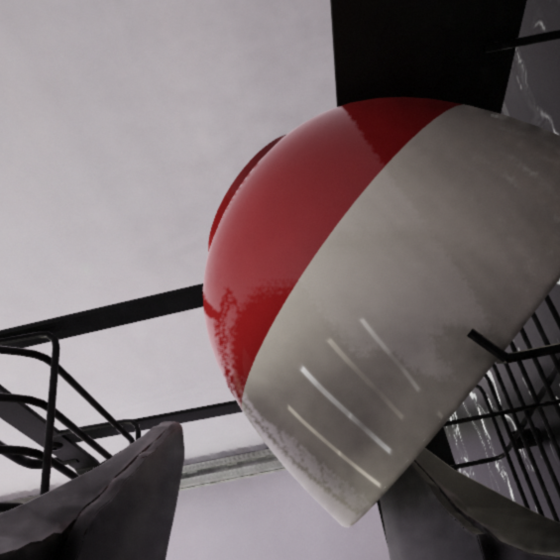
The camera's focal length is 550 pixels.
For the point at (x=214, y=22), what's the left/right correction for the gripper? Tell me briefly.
My estimate is 33 mm to the left.
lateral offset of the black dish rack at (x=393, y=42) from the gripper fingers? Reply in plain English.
30 mm to the right to line up with the black dish rack at (x=393, y=42).
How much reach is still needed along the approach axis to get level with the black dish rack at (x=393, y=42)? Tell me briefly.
About 70 mm along the axis.
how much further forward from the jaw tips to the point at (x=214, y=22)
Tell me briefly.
Approx. 202 mm.
